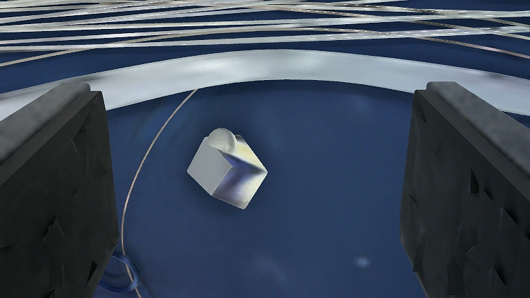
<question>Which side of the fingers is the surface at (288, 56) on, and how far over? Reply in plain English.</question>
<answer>Roughly 8 millimeters right for the surface at (288, 56).</answer>
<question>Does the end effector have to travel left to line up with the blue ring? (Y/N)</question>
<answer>Y</answer>
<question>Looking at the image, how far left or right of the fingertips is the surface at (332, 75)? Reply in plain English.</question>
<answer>I'd say 20 millimeters right.</answer>
